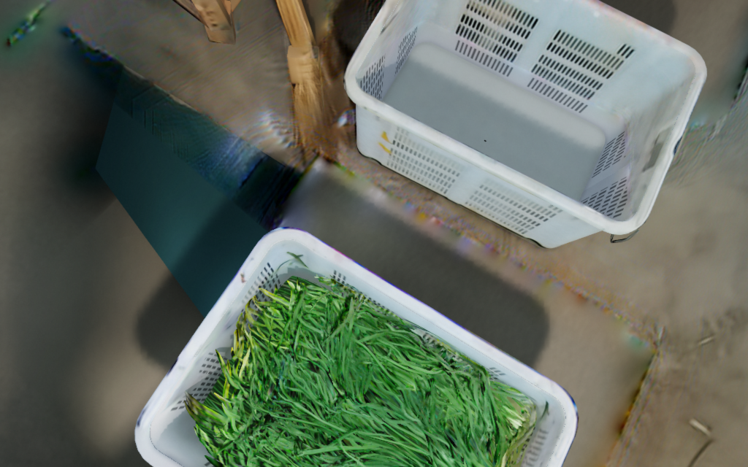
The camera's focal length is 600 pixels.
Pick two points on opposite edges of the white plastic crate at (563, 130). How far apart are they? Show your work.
Actual size ~ 68.4 cm
Edge pixels: (371, 25), (666, 172)
Apparent size = sqrt((666 - 371)**2 + (172 - 25)**2) = 330 px
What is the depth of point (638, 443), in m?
1.456
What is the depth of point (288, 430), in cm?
107.5
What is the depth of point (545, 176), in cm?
159.0
